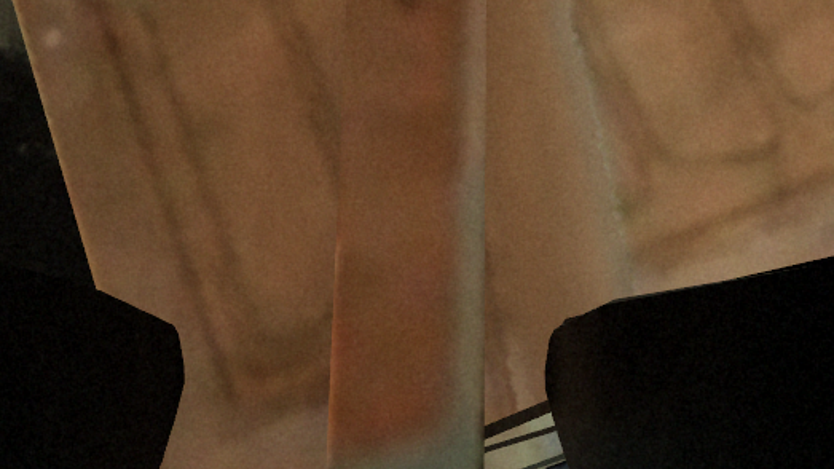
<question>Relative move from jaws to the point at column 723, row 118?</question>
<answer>6.1 centimetres to the right, 1.9 centimetres up and 2.8 centimetres forward.</answer>
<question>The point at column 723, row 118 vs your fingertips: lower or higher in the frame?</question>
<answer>Higher.</answer>
